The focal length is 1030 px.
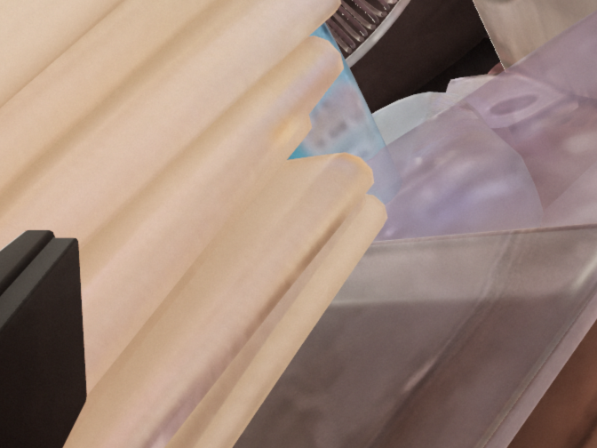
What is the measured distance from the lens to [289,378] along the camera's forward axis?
0.350 meters

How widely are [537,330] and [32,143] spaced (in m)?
0.147

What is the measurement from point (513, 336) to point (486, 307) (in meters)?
0.023

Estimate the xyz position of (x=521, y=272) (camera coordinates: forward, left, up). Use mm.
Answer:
(313, -68, -15)

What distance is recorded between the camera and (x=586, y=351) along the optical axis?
300 millimetres

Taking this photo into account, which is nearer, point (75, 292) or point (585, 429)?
point (75, 292)

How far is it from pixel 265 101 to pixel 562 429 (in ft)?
0.408

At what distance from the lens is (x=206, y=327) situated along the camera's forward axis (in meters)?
0.281

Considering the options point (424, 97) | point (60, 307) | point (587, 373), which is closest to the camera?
point (60, 307)

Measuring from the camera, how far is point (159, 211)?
0.272 m

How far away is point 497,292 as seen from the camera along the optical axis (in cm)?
31.7

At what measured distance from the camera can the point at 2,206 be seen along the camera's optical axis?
0.808ft

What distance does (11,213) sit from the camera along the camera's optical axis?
24.0cm

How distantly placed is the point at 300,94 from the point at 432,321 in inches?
3.31

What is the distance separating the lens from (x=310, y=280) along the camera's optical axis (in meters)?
0.327

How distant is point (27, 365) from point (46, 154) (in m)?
0.164

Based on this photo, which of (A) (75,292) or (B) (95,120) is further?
(B) (95,120)

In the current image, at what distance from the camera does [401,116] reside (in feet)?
2.362

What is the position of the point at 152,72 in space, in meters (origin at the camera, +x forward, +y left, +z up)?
(0.282, 0.040, 0.042)

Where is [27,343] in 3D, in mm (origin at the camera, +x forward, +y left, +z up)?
(107, 28, -12)

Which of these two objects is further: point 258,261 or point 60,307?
point 258,261

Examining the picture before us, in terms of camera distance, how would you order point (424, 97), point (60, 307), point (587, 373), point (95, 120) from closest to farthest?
point (60, 307) → point (95, 120) → point (587, 373) → point (424, 97)

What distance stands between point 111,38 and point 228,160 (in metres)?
0.048
